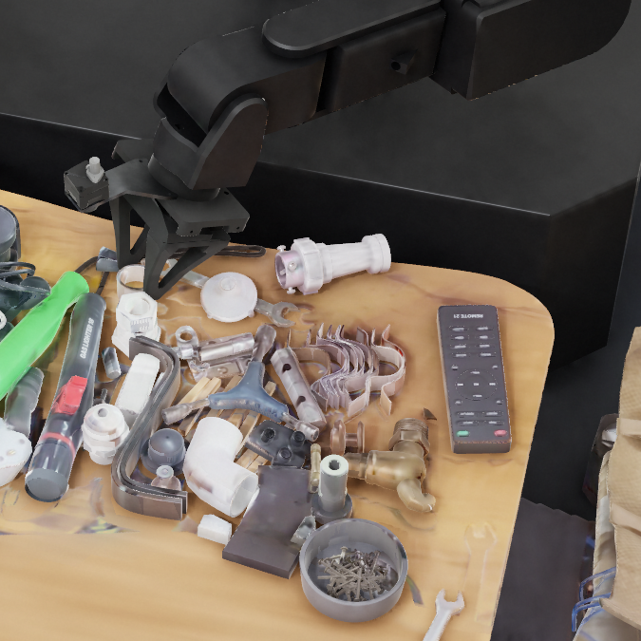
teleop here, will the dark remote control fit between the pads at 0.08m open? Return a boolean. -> True
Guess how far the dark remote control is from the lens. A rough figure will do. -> 2.0m.
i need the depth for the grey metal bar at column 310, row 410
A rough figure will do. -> 2.0m.
